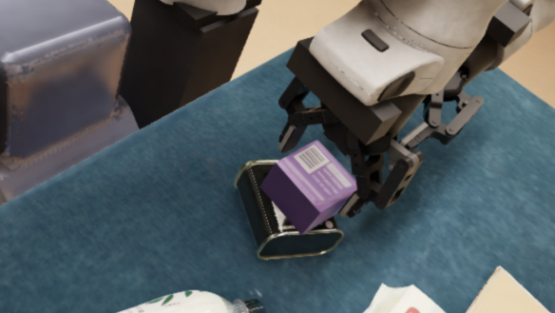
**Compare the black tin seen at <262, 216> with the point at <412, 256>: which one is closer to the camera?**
the black tin seen at <262, 216>

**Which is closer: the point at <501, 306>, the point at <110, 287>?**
the point at <110, 287>

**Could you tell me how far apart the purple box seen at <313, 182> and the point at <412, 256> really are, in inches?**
approx. 7.8 inches

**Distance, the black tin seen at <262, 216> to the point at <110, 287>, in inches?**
approx. 6.4 inches

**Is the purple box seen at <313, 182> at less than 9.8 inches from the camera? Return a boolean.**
false

